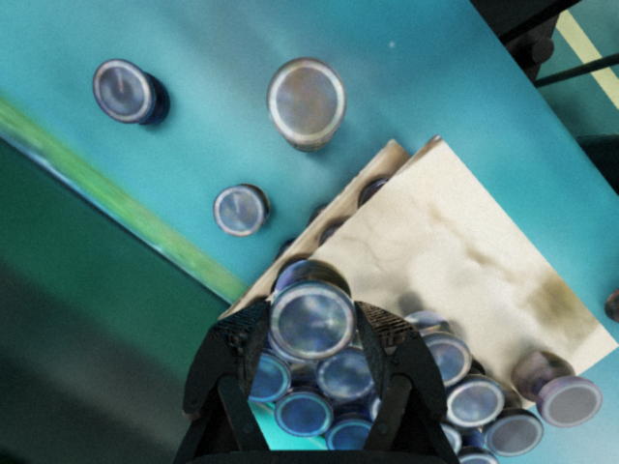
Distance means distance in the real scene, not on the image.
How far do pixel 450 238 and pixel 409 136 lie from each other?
0.140 metres

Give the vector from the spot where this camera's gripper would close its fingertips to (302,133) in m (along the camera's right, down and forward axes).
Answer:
(-0.008, -0.131, 0.002)

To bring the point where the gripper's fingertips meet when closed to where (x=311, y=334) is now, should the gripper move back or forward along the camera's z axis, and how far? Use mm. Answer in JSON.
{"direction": "back", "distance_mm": 22}

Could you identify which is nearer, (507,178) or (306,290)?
(306,290)

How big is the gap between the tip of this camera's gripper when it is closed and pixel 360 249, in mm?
88

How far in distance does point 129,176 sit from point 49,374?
0.379 m

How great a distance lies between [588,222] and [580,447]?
423mm

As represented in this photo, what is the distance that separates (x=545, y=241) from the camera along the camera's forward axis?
36.6cm

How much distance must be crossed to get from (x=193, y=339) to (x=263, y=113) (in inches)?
13.94

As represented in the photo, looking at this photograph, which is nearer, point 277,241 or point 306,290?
point 306,290

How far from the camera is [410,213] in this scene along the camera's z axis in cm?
25.8

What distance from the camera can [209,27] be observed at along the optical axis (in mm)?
296

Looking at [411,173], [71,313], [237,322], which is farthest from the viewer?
[71,313]

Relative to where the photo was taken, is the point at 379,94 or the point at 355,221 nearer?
the point at 355,221

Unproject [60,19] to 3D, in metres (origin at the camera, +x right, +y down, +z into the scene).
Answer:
(-0.275, -0.234, 0.293)

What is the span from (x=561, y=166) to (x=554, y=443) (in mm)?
487

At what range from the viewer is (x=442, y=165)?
0.248 m

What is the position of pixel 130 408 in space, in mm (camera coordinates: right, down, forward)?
(-310, 305, 460)

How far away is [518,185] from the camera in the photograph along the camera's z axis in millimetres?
345

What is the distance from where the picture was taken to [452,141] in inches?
12.98

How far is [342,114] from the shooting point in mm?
203

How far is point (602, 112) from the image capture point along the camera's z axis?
950mm

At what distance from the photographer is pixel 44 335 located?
0.419 metres

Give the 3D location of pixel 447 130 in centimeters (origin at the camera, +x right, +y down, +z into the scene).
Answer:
(16.9, -12.4, 32.6)

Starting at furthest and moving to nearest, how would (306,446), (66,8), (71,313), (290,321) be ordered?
(306,446)
(71,313)
(66,8)
(290,321)

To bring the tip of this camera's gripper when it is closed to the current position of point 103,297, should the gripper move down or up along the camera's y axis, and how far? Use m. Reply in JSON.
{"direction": "down", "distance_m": 0.044}

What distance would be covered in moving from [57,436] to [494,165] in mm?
834
